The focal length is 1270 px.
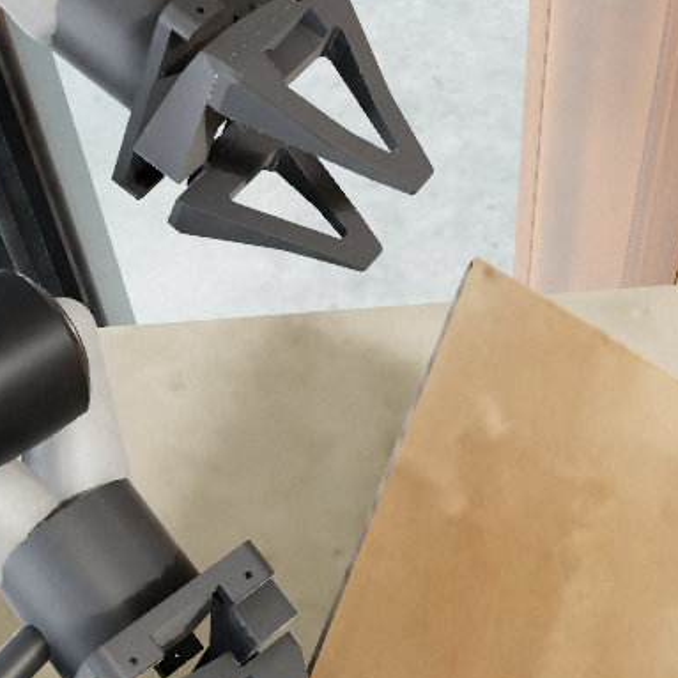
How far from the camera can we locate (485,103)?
1978mm

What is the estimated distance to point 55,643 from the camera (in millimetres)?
399

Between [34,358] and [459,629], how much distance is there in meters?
0.180

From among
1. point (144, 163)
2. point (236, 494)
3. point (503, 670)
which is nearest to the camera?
point (503, 670)

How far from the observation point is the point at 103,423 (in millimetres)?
422

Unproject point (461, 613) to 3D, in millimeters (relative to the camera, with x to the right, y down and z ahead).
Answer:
(44, 98, 457)

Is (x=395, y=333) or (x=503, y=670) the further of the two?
(x=395, y=333)

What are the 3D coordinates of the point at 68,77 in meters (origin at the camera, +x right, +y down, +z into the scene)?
(-0.452, -0.438, 2.090)

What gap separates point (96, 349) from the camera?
0.426 meters

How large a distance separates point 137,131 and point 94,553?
160mm

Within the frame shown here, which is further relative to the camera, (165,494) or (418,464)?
(165,494)

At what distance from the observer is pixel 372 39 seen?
2.089 metres

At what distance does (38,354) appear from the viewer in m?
0.393

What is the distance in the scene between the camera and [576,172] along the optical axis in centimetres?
106.4

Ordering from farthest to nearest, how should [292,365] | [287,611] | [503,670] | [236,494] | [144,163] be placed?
[292,365], [236,494], [144,163], [503,670], [287,611]

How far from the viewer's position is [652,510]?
19.93 inches

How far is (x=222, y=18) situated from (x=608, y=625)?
0.265 m

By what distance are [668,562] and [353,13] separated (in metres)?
0.240

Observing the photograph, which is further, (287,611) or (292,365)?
(292,365)

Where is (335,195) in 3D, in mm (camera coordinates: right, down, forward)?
(-2, -57, 500)

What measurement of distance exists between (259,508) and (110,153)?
1.400 m

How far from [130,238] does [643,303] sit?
1236 mm

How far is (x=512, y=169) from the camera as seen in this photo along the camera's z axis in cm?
188.9
